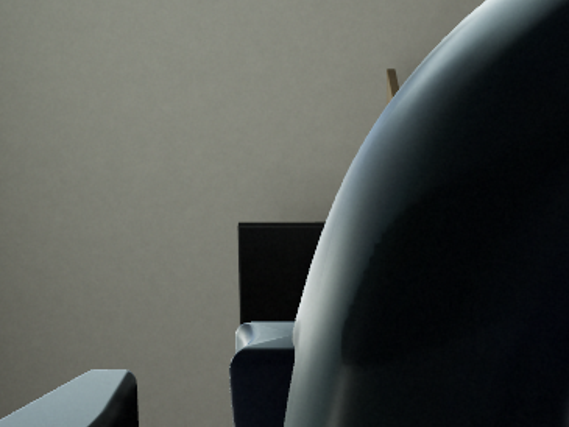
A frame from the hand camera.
Prompt: How far does the surface at (x=423, y=97) lie from the point of view of this shot?
(a) 0.082m
(b) 0.118m
Response: (b)

Prompt: How much distance lies between the surface at (x=460, y=413) and the surface at (x=423, y=97), point to point?
(a) 0.056m
(b) 0.030m
Response: (b)

Prompt: Tell me the distance from the camera to the surface at (x=471, y=284).
(a) 0.053m
(b) 0.112m
(c) 0.012m
(d) 0.025m
Response: (b)

Prompt: Camera distance of the surface at (x=535, y=192)?
(a) 0.186m
(b) 0.316m
(c) 0.110m
(d) 0.537m
Response: (c)

Prompt: how far away is the surface at (x=348, y=290) from the camera in this shot
(a) 0.207m
(b) 0.116m
(c) 0.065m
Response: (b)

